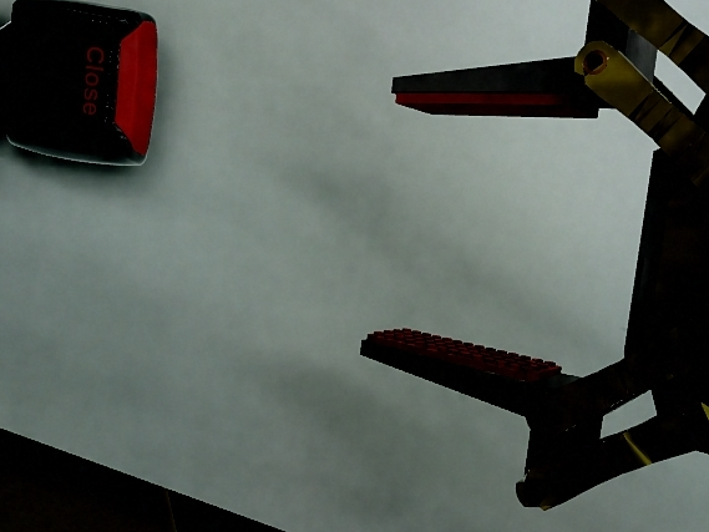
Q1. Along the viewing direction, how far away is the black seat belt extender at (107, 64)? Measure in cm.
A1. roughly 24.7cm

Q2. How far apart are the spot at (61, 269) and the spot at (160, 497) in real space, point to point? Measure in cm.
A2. roughly 33.2cm

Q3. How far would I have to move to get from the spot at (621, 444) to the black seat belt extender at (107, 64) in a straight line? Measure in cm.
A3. roughly 19.2cm

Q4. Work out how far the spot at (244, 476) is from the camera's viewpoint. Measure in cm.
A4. roughly 30.7cm

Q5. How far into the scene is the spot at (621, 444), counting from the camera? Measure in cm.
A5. roughly 18.1cm

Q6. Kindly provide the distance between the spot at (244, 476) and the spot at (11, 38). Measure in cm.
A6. roughly 18.2cm

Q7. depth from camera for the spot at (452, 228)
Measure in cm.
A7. roughly 32.5cm

